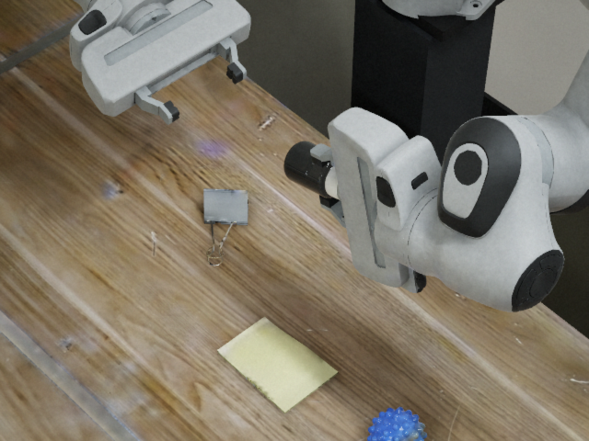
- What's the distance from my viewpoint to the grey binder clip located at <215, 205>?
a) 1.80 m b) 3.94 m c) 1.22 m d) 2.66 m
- a
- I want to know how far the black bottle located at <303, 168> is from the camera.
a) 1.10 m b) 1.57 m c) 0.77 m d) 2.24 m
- b
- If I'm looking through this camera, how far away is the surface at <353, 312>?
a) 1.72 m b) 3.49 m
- a
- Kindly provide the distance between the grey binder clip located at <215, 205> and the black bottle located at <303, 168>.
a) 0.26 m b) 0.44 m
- a
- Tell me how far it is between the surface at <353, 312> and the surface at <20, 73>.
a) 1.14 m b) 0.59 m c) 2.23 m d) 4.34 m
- b
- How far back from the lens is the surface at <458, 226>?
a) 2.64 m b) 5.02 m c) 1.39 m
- c
